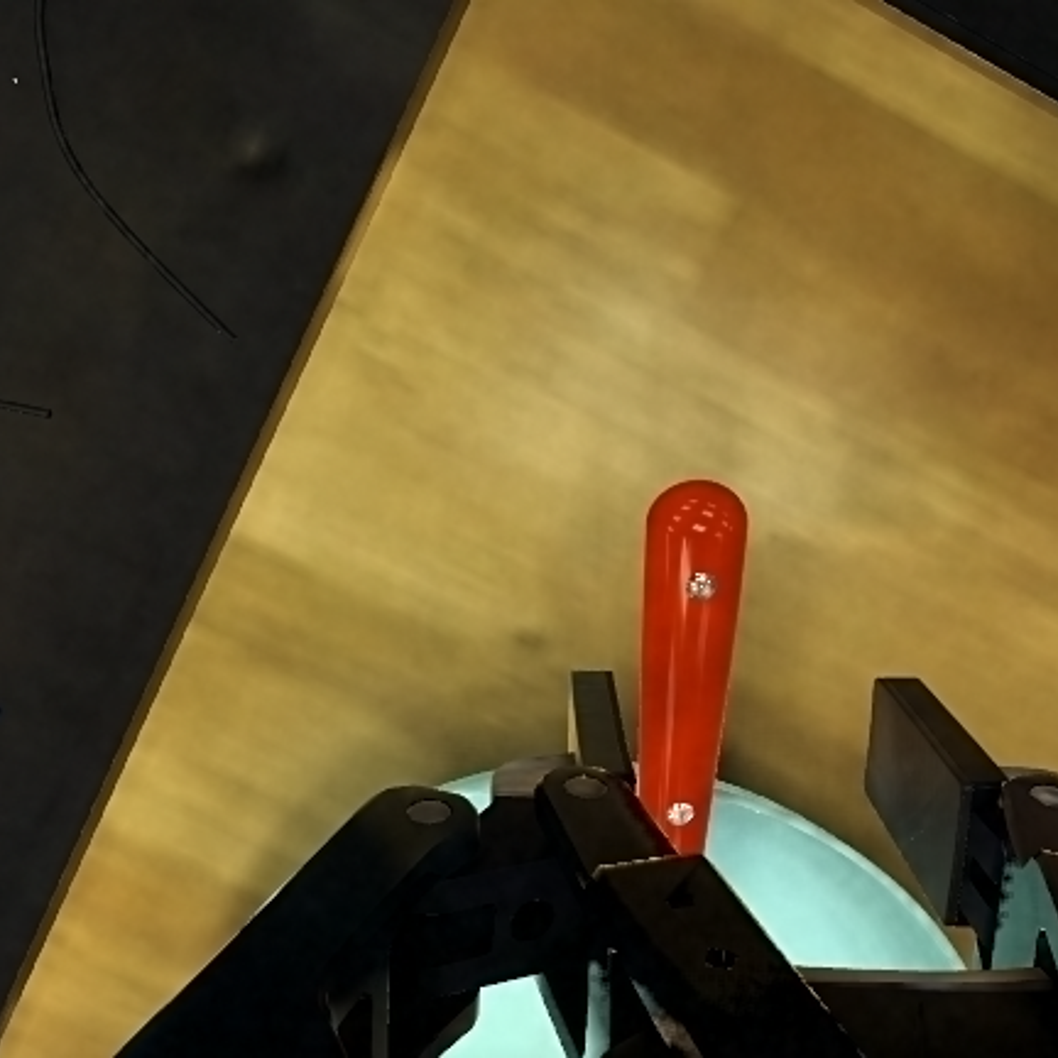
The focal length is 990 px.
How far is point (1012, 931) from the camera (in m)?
0.108
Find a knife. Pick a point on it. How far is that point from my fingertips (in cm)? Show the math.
Where the fingertips would meet: at (734, 720), depth ≈ 16.6 cm
Knife: at (694, 704), depth ≈ 17.9 cm
Forward = object depth - fingertip depth = 17.9 - 16.6 = 1.3 cm
Right of the fingertips ≈ -0.5 cm
Down from the fingertips ≈ -0.1 cm
Total distance = √(forward² + right² + down²) = √(1.3² + (-0.5)² + (-0.1)²) = 1.4 cm
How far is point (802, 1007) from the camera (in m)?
0.077
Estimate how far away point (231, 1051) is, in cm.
7.9
